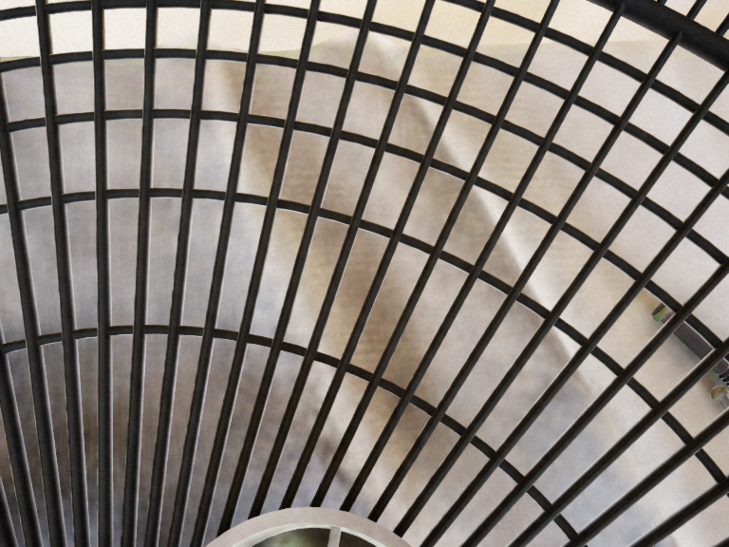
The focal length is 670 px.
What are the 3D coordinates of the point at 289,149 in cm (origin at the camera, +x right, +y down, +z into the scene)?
(-1.6, -2.6, 14.3)

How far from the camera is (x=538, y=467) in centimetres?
12.9

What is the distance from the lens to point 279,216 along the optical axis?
0.178 meters

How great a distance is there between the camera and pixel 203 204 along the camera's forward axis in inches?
6.80

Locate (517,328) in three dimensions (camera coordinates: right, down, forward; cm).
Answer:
(4.1, 1.4, 17.8)

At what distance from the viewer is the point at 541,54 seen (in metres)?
0.216

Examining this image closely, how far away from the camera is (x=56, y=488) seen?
13.2 cm

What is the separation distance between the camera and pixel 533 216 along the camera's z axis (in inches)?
7.85

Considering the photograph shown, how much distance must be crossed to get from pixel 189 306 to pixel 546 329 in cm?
8.8

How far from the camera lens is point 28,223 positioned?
16.6 centimetres

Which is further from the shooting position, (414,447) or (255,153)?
(255,153)

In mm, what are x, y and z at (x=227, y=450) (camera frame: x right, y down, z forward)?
(-33, 43, 163)

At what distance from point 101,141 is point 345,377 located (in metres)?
0.080

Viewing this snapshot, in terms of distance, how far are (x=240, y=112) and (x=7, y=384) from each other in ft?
0.238

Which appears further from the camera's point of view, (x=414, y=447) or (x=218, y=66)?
(x=218, y=66)

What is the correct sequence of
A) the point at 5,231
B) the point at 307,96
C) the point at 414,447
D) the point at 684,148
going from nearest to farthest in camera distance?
the point at 414,447, the point at 5,231, the point at 307,96, the point at 684,148

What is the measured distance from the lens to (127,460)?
0.131 metres

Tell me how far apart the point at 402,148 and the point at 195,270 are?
6.5cm

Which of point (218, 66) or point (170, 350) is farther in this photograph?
point (218, 66)

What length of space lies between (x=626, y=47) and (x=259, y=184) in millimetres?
135

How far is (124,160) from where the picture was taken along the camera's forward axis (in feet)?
0.577

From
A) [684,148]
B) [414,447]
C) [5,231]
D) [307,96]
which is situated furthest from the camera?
[684,148]

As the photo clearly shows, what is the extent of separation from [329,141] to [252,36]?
29 millimetres
